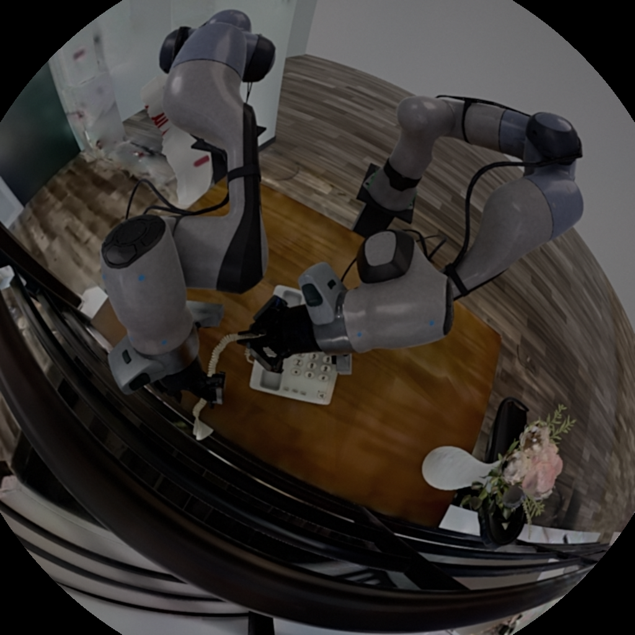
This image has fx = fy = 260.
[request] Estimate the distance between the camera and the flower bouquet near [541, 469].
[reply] around 232 millimeters
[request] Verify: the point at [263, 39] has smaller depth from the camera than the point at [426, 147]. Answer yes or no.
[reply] yes
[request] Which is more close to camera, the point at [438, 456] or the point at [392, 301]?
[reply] the point at [392, 301]
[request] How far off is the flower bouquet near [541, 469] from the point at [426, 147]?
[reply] around 714 millimeters
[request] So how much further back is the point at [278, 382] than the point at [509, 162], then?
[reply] around 226 millimeters
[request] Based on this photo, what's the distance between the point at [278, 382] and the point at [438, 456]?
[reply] around 384 millimeters
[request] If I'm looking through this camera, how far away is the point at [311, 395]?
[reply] around 494 millimeters
